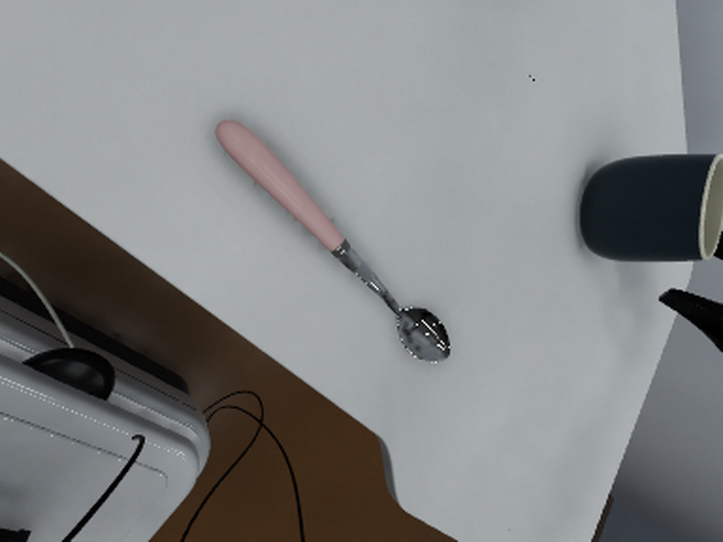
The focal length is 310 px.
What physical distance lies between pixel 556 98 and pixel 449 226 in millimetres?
151

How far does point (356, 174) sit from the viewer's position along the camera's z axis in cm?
15.0

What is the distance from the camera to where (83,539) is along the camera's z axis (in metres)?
0.47

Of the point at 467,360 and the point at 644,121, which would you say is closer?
the point at 467,360

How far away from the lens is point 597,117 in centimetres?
25.9

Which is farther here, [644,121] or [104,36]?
[644,121]

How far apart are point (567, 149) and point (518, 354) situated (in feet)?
0.58

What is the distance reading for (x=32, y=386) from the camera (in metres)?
0.44

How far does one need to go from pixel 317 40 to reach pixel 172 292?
0.79 m

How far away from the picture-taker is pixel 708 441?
1.00 metres

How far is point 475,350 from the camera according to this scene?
0.21 meters

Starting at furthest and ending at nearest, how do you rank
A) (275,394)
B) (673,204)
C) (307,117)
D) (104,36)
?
1. (275,394)
2. (673,204)
3. (307,117)
4. (104,36)

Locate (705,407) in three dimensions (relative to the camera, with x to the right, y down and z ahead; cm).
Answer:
(114.5, 45.5, 87.8)

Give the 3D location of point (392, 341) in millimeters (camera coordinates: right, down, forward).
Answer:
(19, 39, 173)

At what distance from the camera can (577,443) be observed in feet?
1.04

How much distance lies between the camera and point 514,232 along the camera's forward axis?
21.6 cm

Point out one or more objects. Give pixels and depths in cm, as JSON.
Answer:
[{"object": "pink-handled spoon", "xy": [245, 151], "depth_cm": 11.8}, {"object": "dark blue cup", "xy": [682, 226], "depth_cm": 19.3}]

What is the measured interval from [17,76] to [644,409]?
175.7 cm
